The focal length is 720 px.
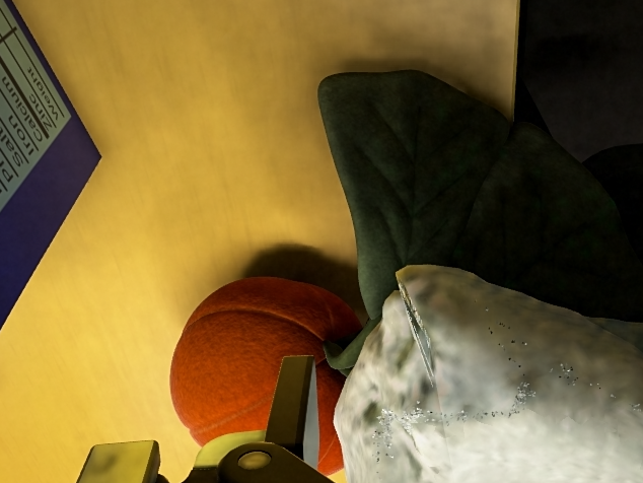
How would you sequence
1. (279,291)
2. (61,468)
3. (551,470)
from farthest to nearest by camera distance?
(61,468) → (279,291) → (551,470)

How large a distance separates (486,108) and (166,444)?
0.767 ft

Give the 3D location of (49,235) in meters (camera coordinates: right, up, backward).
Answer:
(-0.084, 0.002, -0.222)

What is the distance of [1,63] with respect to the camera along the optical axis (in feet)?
0.716

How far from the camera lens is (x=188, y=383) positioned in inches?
9.94

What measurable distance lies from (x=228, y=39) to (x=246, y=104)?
2.4 centimetres

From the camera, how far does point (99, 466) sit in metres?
0.106

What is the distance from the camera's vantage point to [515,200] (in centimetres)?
24.0

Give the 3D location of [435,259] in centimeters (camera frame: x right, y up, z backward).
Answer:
(3.7, -0.6, -23.2)

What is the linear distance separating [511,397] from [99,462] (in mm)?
90

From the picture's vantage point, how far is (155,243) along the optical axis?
0.949 ft

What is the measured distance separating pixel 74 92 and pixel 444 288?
15.1cm

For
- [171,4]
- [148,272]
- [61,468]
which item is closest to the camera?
[171,4]

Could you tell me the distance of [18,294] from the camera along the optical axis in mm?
201

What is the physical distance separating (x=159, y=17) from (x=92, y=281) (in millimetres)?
120

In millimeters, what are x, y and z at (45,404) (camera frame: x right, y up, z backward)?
(-133, -78, -348)

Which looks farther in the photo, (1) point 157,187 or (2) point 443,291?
(1) point 157,187

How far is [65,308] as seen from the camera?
311mm

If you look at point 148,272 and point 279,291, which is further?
point 148,272

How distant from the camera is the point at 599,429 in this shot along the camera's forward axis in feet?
0.500

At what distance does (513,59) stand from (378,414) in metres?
0.128

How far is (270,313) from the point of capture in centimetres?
25.4
